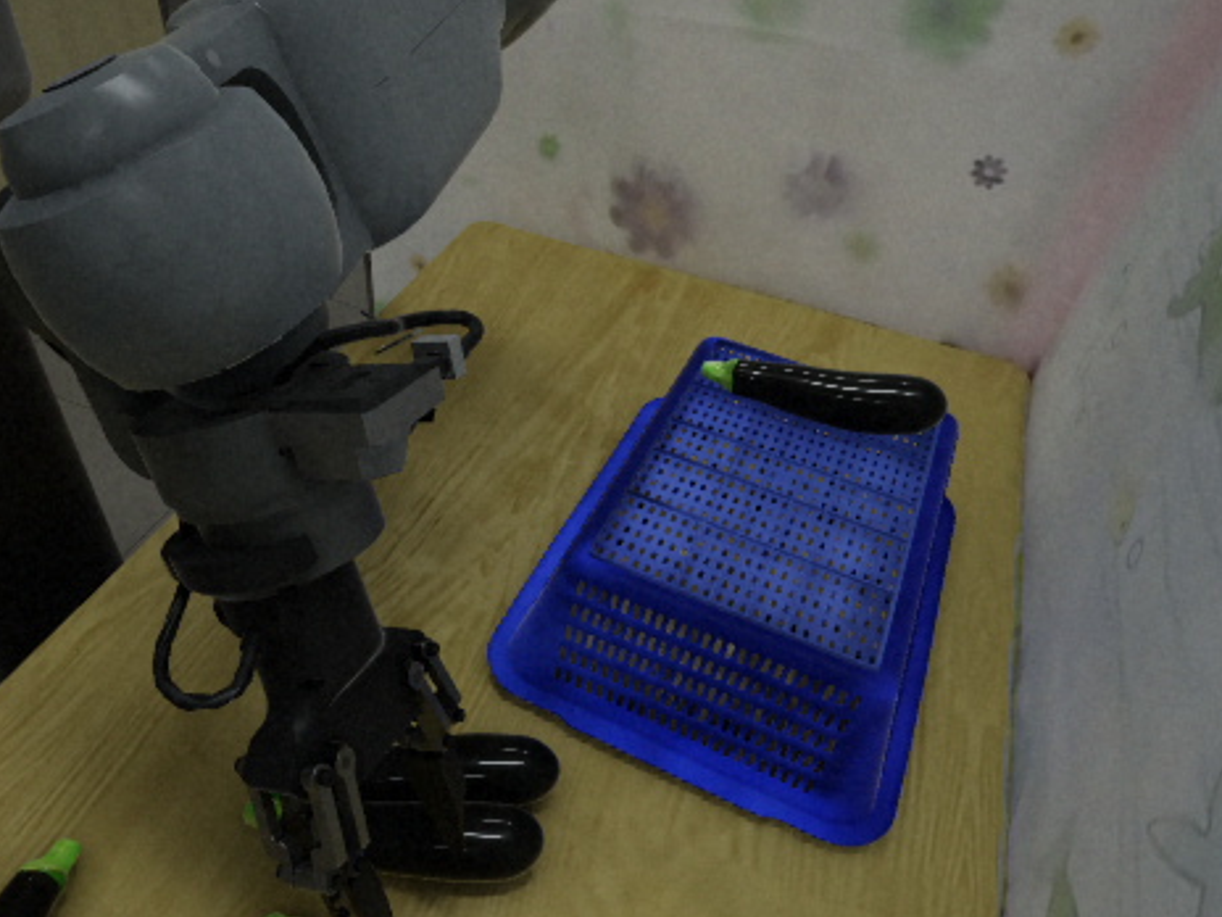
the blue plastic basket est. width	27.5 centimetres
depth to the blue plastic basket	47.0 centimetres
